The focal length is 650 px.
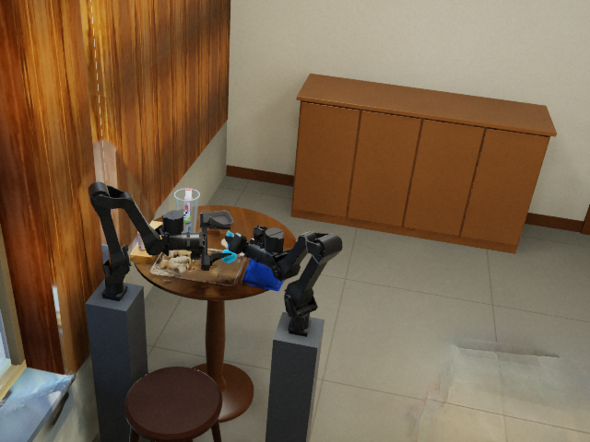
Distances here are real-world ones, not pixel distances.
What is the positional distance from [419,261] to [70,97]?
2434mm

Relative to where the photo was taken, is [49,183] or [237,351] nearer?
[49,183]

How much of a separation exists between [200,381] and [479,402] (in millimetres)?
1336

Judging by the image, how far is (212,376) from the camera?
2735 millimetres

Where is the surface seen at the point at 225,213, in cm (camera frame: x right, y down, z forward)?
(-27.9, -3.1, 262.0)

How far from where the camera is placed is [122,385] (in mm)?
2260

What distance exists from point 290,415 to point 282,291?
1341mm

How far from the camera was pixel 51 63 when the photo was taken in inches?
70.90

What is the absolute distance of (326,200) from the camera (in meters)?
4.030

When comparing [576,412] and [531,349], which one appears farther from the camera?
[531,349]

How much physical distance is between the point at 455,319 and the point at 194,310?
4.416ft

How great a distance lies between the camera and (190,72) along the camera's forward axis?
3450 mm

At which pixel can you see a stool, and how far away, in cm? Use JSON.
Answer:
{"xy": [169, 396], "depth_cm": 218.6}

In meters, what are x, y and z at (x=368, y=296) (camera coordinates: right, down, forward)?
(0.392, 0.407, 3.501)

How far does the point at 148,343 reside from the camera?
3067mm

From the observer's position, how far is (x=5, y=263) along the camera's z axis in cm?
202.0

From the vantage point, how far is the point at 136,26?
8.815ft

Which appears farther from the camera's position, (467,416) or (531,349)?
(531,349)
